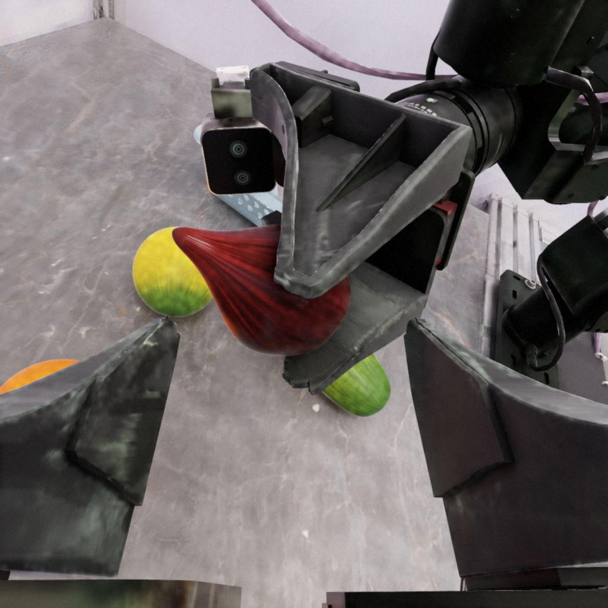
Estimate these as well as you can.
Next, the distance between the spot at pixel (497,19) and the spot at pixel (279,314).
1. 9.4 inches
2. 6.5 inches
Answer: 2. 6.5 inches
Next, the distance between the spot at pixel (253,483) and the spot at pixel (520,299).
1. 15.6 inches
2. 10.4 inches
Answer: 1. 15.6 inches
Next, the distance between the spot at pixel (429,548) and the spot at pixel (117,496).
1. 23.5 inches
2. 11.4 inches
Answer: 2. 11.4 inches
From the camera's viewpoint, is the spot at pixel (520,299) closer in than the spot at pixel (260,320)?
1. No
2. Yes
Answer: 1. No
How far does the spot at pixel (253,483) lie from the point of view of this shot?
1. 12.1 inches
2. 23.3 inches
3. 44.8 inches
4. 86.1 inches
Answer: 1. 12.1 inches
